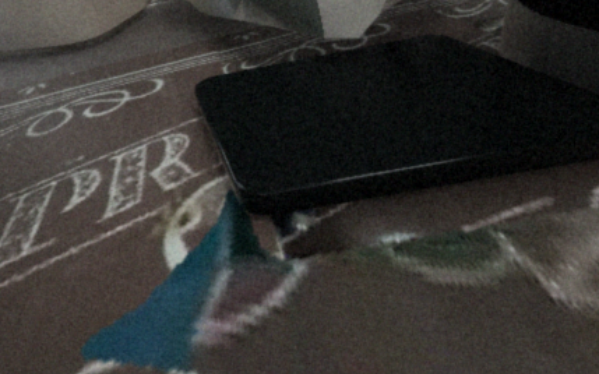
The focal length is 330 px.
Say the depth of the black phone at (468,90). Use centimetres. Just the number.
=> 9.9
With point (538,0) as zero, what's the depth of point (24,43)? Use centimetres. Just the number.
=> 10.0
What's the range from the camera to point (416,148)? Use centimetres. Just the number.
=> 8.4
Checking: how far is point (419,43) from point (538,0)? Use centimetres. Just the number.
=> 3.8
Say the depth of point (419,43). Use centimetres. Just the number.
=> 12.4
